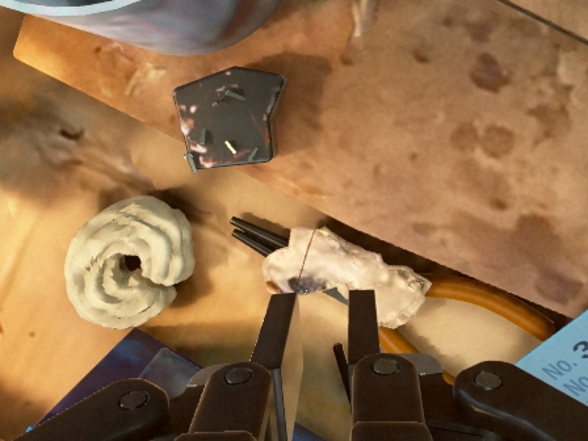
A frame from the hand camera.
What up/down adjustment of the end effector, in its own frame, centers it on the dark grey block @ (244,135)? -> 3.7 centimetres up
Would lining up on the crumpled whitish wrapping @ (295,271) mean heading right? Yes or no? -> no
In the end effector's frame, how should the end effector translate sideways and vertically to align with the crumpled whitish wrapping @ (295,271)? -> 1.8 centimetres left / 2.7 centimetres down
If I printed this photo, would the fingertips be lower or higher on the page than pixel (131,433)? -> higher
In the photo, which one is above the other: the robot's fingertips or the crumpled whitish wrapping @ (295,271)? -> the crumpled whitish wrapping @ (295,271)
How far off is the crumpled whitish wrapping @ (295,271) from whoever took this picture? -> 26.9 centimetres
